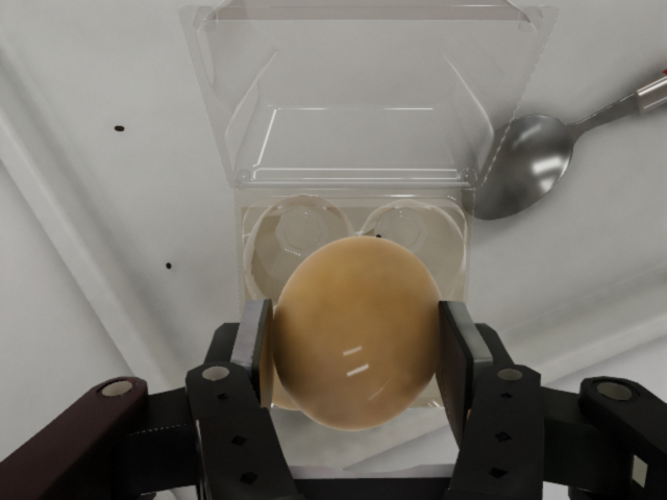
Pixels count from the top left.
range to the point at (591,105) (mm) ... 327
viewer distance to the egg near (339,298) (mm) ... 166
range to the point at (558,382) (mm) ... 379
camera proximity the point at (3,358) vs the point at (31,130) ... point at (31,130)
